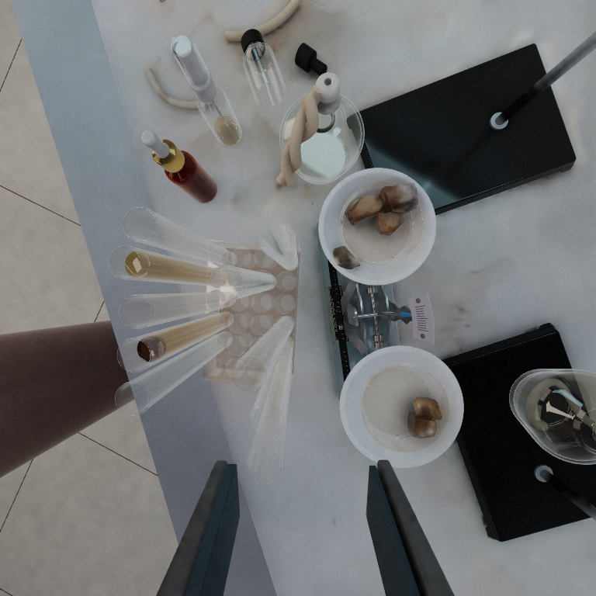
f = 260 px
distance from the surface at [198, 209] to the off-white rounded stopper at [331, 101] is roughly 17.5 cm
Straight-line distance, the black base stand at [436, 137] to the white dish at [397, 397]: 25.2 cm.
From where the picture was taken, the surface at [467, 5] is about 26.9 cm away.
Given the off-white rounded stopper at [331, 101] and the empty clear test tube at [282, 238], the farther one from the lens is the off-white rounded stopper.
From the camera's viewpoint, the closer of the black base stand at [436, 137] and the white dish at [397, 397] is the white dish.
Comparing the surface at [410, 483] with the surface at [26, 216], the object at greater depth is the surface at [26, 216].
